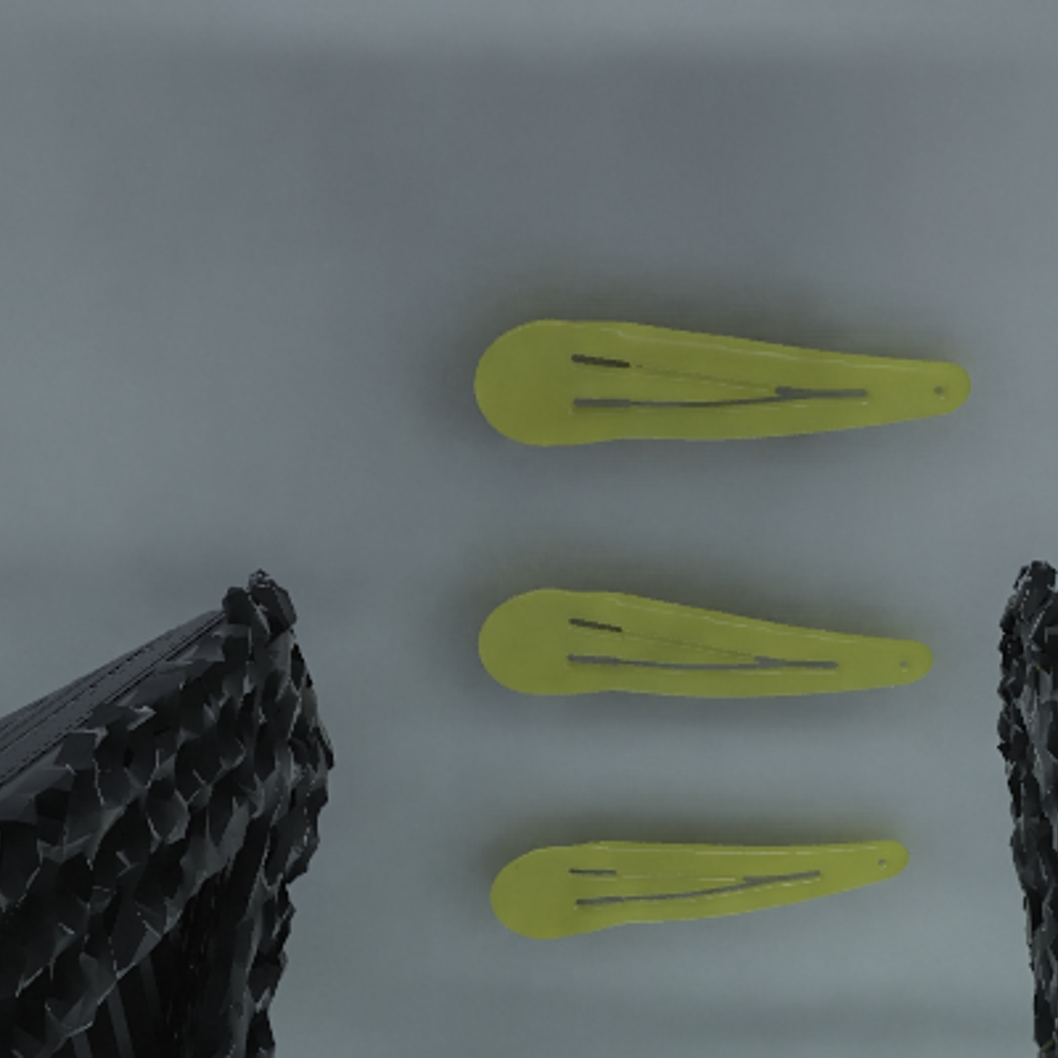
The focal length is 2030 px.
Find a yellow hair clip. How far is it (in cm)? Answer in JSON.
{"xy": [710, 366], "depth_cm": 18.2}
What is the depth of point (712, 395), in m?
0.184
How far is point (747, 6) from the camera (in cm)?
16.9
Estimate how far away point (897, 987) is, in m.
0.231
